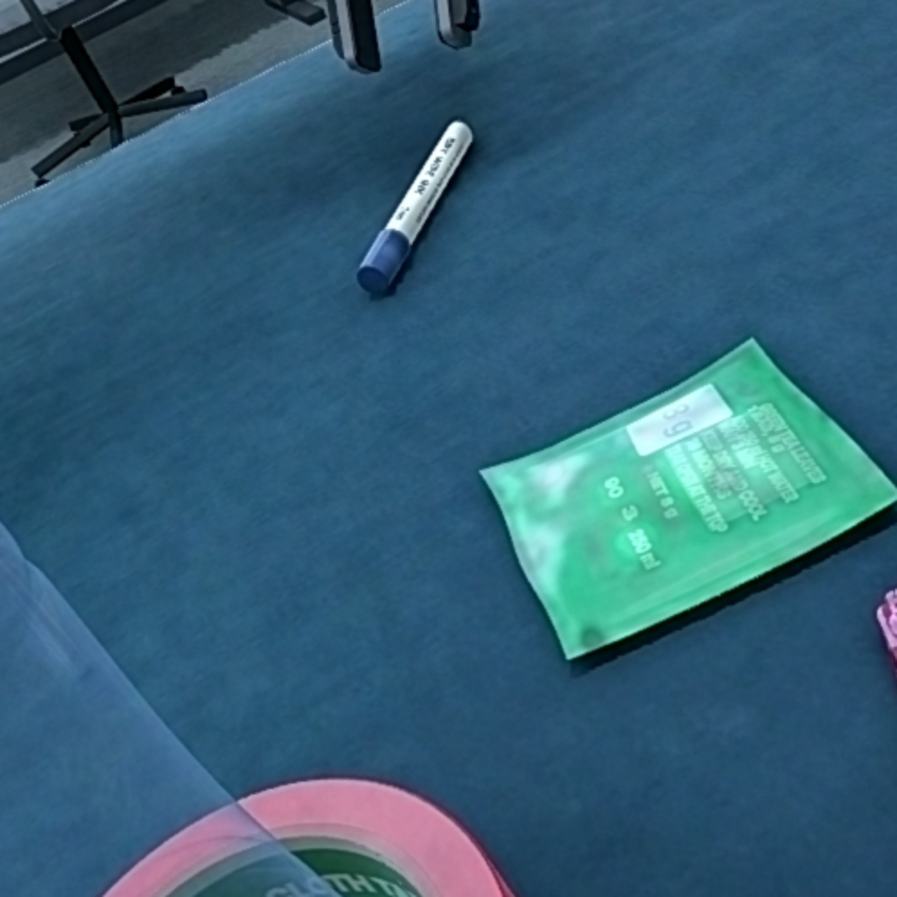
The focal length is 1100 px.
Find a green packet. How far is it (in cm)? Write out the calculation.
Location: (674, 546)
Edges: (524, 569), (831, 420)
Size in pixels = sqrt((831 - 524)**2 + (569 - 420)**2) = 341 px
True size ~ 9.6 cm
Depth = focal length * true size / size in pixels = 1100 * 9.6 / 341 = 31.0 cm
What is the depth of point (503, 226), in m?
0.48
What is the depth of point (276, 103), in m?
0.74
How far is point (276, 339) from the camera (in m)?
0.48
